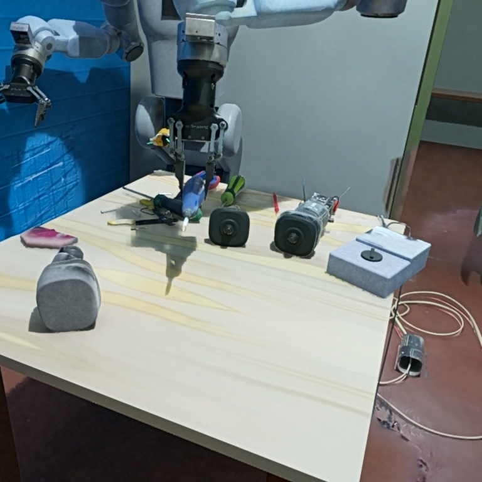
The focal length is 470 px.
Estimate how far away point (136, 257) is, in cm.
76.3
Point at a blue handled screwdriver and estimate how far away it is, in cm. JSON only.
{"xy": [197, 189], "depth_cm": 70.5}
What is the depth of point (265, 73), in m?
1.622
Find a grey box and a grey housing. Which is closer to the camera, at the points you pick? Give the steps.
Grey box: at (358, 262), depth ≈ 71.8 cm
Grey housing: at (69, 287), depth ≈ 55.9 cm
Compare the depths: 55.9 < 71.8
Answer: grey housing
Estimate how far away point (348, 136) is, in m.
1.597
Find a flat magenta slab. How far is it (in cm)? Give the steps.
Location: (59, 241)
Opposite edges: (20, 236), (78, 239)
Size in pixels = √((78 - 20)² + (239 - 236)²) = 58 px
Physical size ≈ 9.4 cm
Distance from the camera = focal length × physical size / size in pixels = 470 × 9.4 / 58 = 76.2 cm
